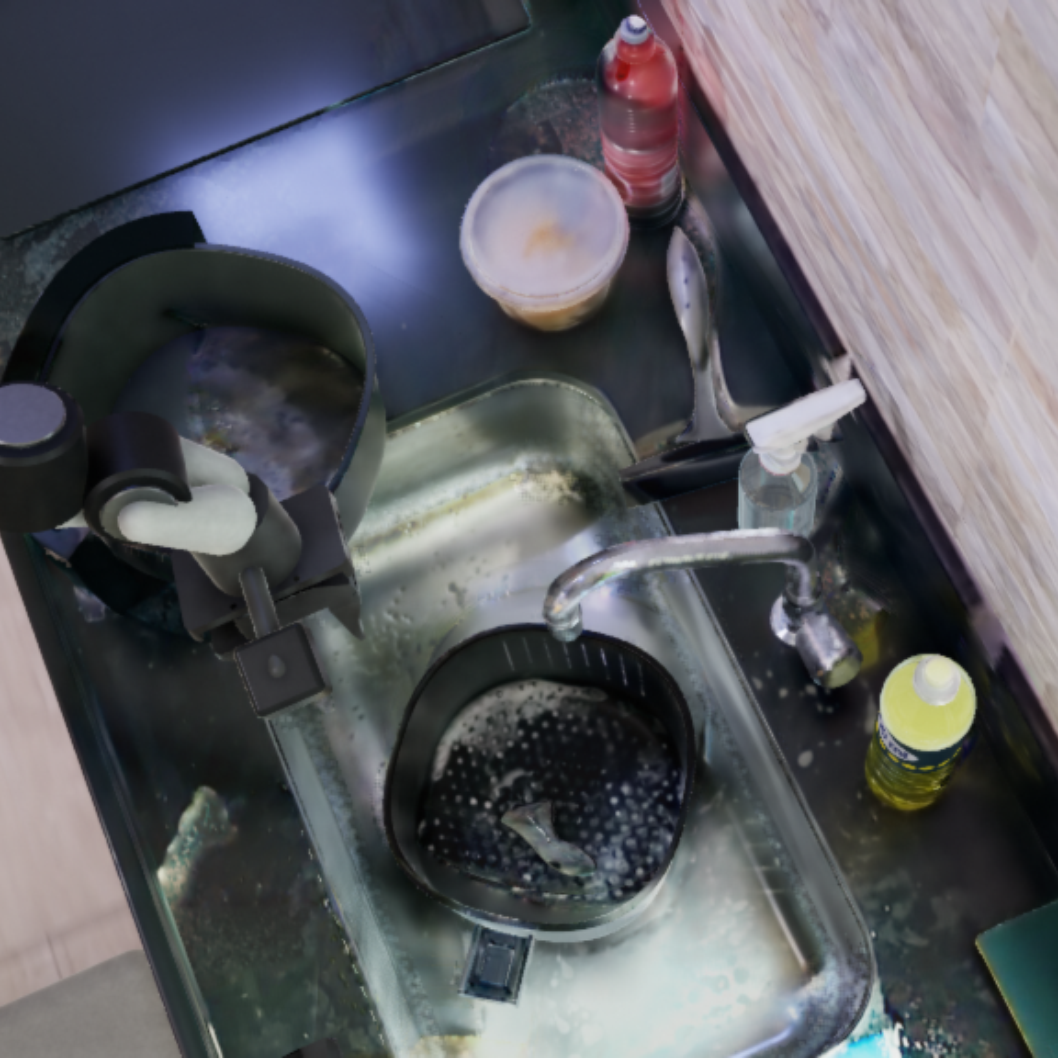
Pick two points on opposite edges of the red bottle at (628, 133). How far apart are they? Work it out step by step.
Physical size ≈ 5.6 cm
Opposite edges: (600, 136), (679, 130)
Size in the image = √((679 - 600)² + (136 - 130)²) = 79 px
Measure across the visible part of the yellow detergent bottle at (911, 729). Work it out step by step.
Physical size ≈ 5.4 cm
Opposite edges: (876, 718), (962, 746)
Size in the image = √((962 - 876)² + (746 - 718)²) = 90 px
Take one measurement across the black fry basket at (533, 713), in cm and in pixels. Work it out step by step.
Physical size ≈ 21.2 cm
Opposite edges: (384, 782), (677, 847)
Size in the image = √((677 - 384)² + (847 - 782)²) = 300 px
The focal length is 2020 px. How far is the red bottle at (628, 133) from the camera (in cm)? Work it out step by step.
Depth = focal length × physical size / size in the image = 2020 × 5.6 / 79 = 143.2 cm
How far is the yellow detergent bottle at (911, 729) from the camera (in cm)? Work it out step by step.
Depth = focal length × physical size / size in the image = 2020 × 5.4 / 90 = 121.2 cm
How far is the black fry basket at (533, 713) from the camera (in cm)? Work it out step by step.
Depth = focal length × physical size / size in the image = 2020 × 21.2 / 300 = 142.7 cm
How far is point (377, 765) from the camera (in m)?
1.537
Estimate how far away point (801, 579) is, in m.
1.281
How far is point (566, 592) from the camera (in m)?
1.142
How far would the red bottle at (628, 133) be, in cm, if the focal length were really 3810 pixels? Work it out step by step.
Depth = focal length × physical size / size in the image = 3810 × 5.6 / 79 = 270.1 cm
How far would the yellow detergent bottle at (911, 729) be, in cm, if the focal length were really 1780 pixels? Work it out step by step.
Depth = focal length × physical size / size in the image = 1780 × 5.4 / 90 = 106.8 cm
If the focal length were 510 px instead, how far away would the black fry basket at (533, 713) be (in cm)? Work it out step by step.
Depth = focal length × physical size / size in the image = 510 × 21.2 / 300 = 36.0 cm
